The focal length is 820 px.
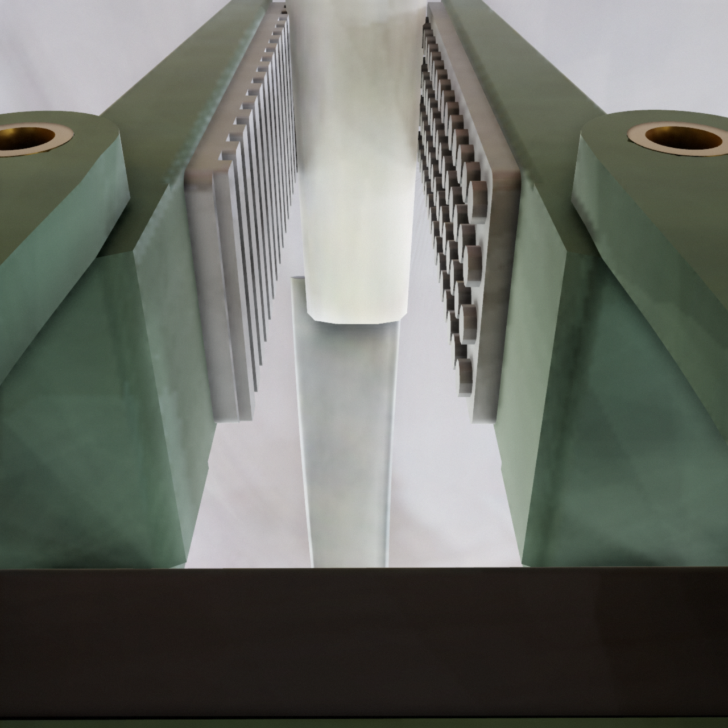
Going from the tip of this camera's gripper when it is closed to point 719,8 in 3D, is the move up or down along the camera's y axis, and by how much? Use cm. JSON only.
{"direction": "up", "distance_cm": 2.6}

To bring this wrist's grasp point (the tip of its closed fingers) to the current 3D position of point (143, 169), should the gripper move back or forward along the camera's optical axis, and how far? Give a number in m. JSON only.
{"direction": "back", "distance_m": 0.062}

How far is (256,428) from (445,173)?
0.135m

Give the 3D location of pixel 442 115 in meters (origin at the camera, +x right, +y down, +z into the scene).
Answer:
(0.008, -0.024, 0.081)

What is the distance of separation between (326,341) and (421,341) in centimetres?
5.7

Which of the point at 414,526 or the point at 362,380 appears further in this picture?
the point at 414,526

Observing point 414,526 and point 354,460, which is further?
point 414,526

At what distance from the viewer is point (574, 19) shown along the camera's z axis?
151 millimetres

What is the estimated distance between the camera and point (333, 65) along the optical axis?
0.106 m

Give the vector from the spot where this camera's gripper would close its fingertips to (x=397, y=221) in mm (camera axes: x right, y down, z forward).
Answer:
(6, 18, 3)

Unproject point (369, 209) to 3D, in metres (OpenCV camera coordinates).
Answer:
(0.001, -0.022, 0.117)

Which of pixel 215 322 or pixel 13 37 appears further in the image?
pixel 13 37

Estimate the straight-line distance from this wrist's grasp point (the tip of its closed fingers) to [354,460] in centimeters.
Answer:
6.7

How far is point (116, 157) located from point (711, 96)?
0.146 metres

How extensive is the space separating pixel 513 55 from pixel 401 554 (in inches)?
6.67

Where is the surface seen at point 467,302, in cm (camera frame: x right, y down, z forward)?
(0.9, -0.5, 6.7)

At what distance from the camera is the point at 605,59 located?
15.5 cm

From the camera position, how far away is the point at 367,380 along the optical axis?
141 mm

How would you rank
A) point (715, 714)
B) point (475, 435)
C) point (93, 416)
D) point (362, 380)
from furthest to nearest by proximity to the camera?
1. point (475, 435)
2. point (362, 380)
3. point (93, 416)
4. point (715, 714)

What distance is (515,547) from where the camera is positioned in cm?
22.7

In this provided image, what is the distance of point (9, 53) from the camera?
0.154 meters

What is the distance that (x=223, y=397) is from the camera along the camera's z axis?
0.066m

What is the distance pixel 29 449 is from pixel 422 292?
0.139 metres

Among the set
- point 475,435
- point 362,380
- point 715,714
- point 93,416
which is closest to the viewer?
point 715,714

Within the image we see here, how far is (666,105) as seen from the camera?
16.0 cm

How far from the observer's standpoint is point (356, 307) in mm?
126
